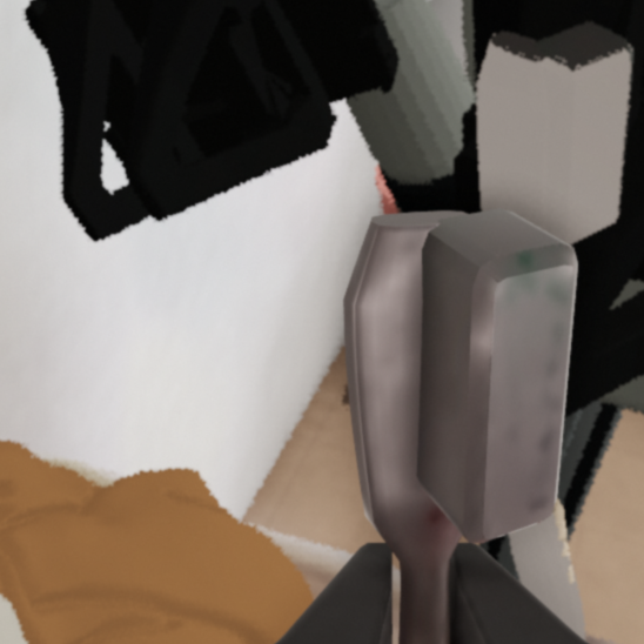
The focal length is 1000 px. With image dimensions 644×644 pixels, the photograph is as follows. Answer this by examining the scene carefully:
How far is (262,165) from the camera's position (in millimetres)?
108

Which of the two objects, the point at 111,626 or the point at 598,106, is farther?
the point at 111,626

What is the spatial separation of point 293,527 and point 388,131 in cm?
5.8

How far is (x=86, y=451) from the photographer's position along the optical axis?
139 millimetres

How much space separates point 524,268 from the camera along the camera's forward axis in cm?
7.1

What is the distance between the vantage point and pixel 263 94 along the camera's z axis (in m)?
0.104

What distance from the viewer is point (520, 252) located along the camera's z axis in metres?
0.071

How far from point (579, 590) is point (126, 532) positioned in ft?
0.214

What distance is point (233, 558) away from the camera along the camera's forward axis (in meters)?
0.141

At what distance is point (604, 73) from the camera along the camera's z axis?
0.300ft

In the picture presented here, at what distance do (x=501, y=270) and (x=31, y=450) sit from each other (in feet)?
0.304

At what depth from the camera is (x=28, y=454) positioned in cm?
14.3

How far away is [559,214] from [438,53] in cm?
1.9

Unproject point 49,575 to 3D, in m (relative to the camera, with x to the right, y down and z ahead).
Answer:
(-0.042, 0.040, 0.157)

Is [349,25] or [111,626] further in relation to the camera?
[111,626]

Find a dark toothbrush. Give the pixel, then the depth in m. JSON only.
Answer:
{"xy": [481, 375], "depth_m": 0.072}

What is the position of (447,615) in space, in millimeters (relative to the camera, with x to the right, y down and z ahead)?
(12, 28, 95)
